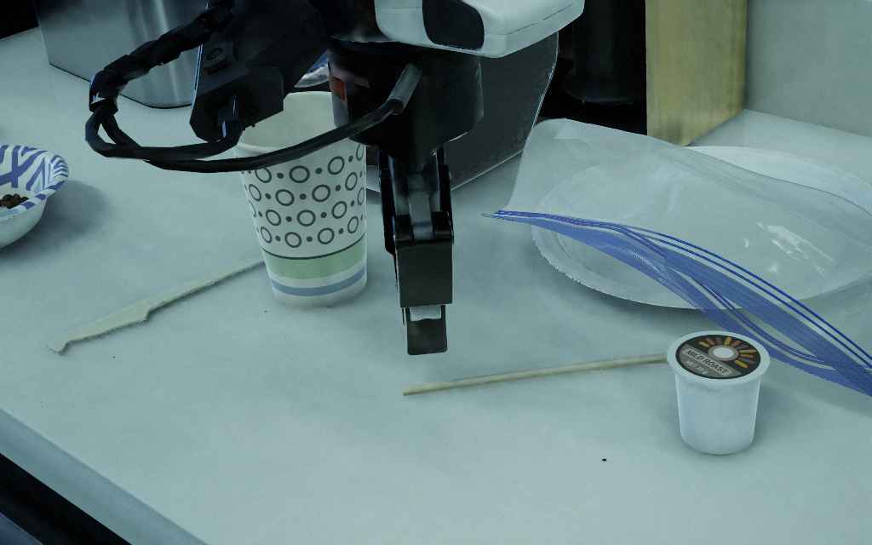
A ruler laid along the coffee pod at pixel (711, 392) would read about 62 mm.
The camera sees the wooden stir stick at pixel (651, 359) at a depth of 749 mm.
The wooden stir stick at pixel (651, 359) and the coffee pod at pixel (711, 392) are 99 mm apart.
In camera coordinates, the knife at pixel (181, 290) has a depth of 866 mm.
